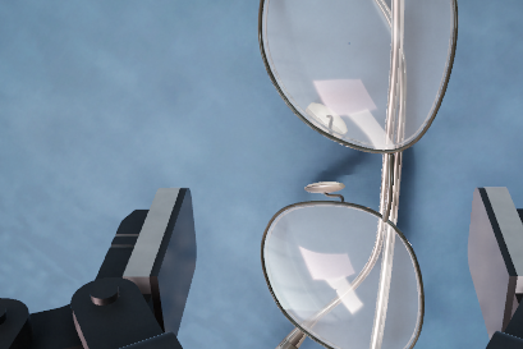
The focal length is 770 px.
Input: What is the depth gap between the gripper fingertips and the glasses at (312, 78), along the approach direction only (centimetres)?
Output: 1.9 cm forward.
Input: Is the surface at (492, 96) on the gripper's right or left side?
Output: Should be right.
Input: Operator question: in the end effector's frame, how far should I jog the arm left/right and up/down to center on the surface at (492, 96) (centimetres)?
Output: Move the gripper 4.2 cm to the right and 1.8 cm up.
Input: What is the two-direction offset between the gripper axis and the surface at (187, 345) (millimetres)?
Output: The alignment correction needed for the surface at (187, 345) in the gripper frame is 45 mm to the left and 67 mm down.
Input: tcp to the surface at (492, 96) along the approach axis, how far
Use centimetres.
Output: Around 3.3 cm forward.
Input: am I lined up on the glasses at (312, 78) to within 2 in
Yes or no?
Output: yes
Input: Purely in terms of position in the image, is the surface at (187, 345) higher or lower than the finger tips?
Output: In the image, the surface at (187, 345) appears lower than the finger tips.
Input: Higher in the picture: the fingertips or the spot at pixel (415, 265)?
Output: The fingertips are higher in the picture.
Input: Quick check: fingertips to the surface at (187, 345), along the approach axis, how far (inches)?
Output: The surface at (187, 345): 1.3 in.
